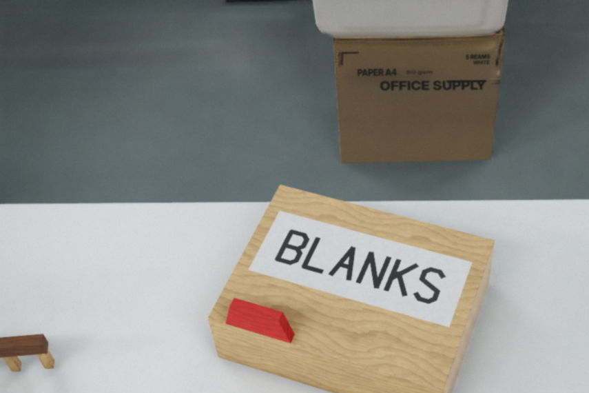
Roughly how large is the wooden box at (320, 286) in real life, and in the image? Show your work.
Physical size ≈ 15.6 cm
Opposite edges: (238, 261), (471, 334)
Size in pixels = √((471 - 238)² + (334 - 261)²) = 244 px
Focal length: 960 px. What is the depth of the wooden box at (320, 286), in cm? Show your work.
Depth = focal length × physical size / size in pixels = 960 × 15.6 / 244 = 61.4 cm
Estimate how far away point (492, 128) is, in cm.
181.4
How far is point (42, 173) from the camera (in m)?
1.90
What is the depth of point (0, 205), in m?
0.72
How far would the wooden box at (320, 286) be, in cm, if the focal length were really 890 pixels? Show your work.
Depth = focal length × physical size / size in pixels = 890 × 15.6 / 244 = 56.9 cm
